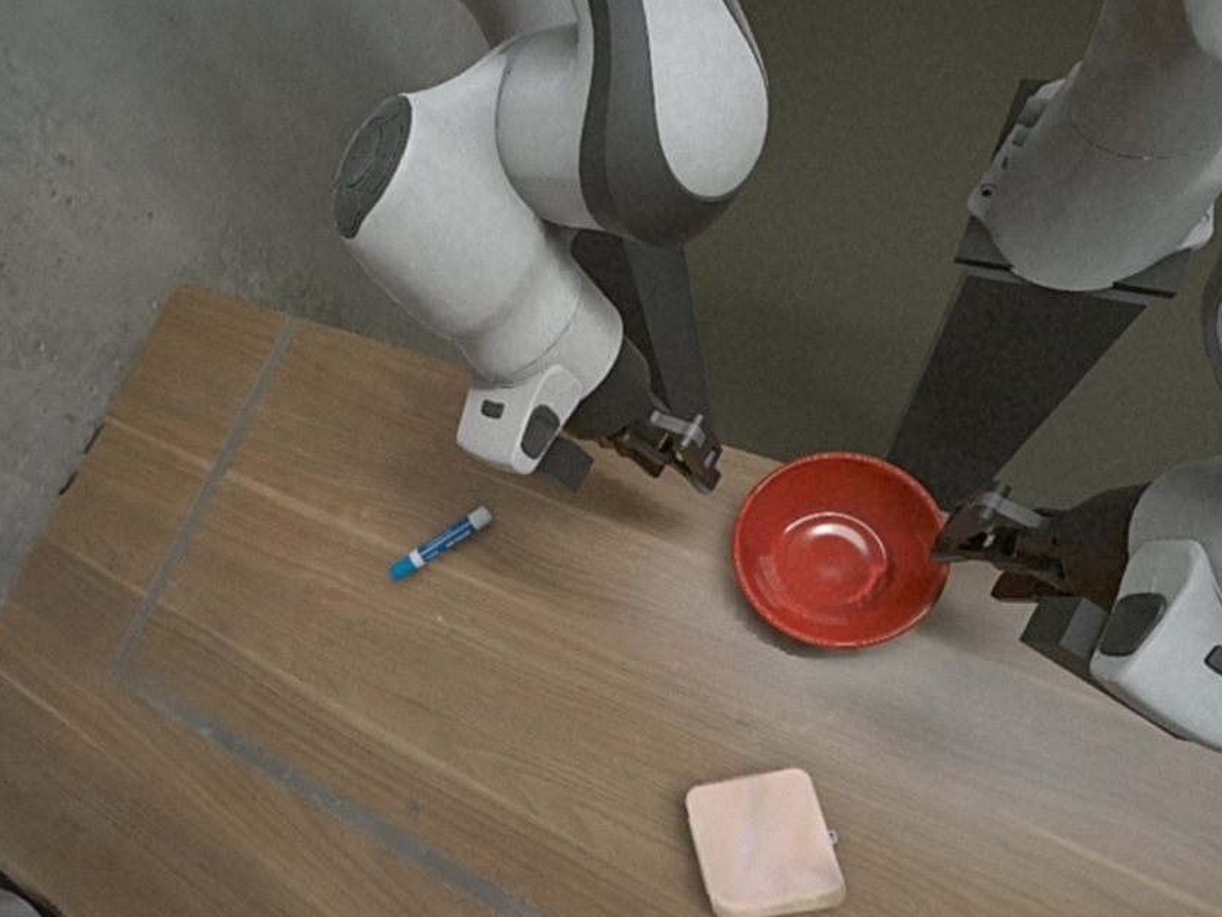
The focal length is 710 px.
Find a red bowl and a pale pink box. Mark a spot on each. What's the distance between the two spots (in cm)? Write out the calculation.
Red bowl: pixel (824, 517), depth: about 63.9 cm
Pale pink box: pixel (789, 858), depth: about 53.3 cm
Offset across the image: about 26.5 cm
Depth offset = 63.9 - 53.3 = 10.6 cm
Total distance = sqrt(offset across the image^2 + depth offset^2) = sqrt(26.5^2 + 10.6^2) = 28.5 cm
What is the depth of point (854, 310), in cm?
158.0
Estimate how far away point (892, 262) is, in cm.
158.4
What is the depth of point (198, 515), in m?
0.868
